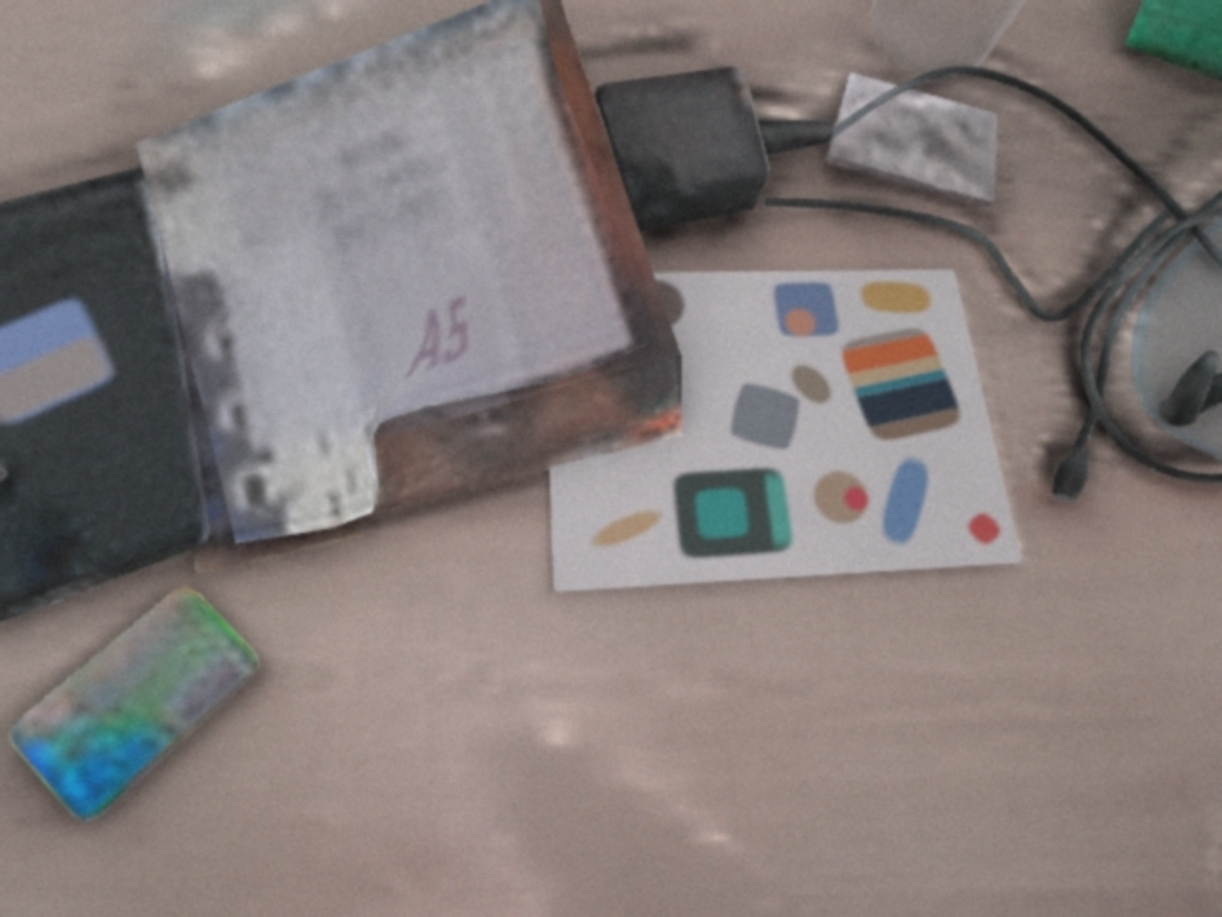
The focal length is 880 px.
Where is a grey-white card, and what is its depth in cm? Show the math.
Pixel: (905, 155)
Edges: (856, 122), (994, 161)
Span in the image = √((994 − 856)² + (161 − 122)²) = 143 px
Actual span ≈ 7.3 cm
Distance from the camera = focal length × actual span ÷ span in the image = 880 × 7.3 ÷ 143 = 44.9 cm
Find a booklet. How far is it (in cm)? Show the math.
Pixel: (447, 272)
Edges: (181, 343), (629, 204)
Span in the image = √((629 − 181)² + (343 − 204)²) = 469 px
Actual span ≈ 20.0 cm
Distance from the camera = focal length × actual span ÷ span in the image = 880 × 20.0 ÷ 469 = 37.5 cm
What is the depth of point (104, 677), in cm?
32.9
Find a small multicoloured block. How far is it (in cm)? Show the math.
Pixel: (159, 686)
Edges: (95, 654), (175, 748)
Span in the image = √((175 − 95)² + (748 − 654)²) = 123 px
Actual span ≈ 4.7 cm
Distance from the camera = focal length × actual span ÷ span in the image = 880 × 4.7 ÷ 123 = 33.6 cm
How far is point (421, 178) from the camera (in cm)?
38.1
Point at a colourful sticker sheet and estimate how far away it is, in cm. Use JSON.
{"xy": [781, 379], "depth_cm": 40.1}
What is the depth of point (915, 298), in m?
0.421
